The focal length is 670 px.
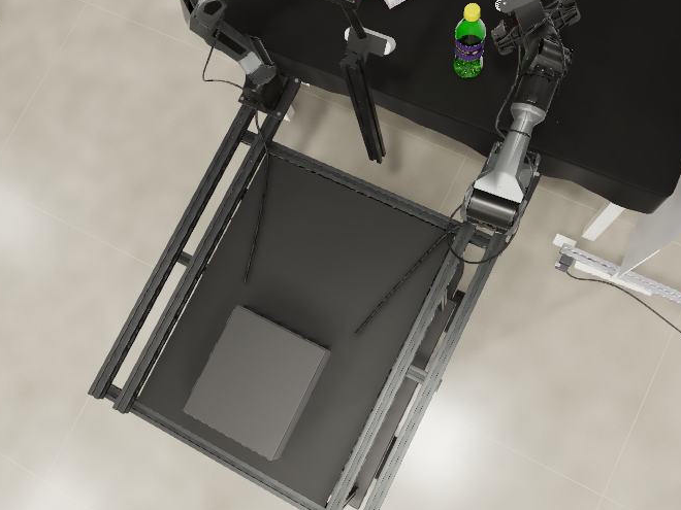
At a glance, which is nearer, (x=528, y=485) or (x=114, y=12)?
(x=528, y=485)

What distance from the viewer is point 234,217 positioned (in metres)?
1.62

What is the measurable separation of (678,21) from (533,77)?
641 mm

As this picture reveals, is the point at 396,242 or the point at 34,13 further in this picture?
the point at 34,13

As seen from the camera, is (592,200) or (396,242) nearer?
(396,242)

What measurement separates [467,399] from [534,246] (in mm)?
533

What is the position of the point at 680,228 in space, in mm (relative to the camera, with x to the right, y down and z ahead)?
(719, -57, 1433)

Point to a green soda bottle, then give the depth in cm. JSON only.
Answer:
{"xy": [468, 41], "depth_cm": 136.5}

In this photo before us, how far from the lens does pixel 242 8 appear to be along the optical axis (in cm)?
165.5

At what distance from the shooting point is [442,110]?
1.52 meters

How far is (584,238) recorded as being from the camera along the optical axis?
2.16 meters

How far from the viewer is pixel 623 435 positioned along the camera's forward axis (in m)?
2.03

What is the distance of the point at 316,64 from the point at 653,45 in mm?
753

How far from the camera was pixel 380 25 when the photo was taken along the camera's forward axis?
1591 millimetres

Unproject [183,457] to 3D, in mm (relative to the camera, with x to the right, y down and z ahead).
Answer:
(-515, 666, 2206)

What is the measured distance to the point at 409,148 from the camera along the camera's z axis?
230.7 cm

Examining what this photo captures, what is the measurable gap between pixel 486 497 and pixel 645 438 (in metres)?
0.50

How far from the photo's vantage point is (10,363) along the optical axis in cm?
236.3
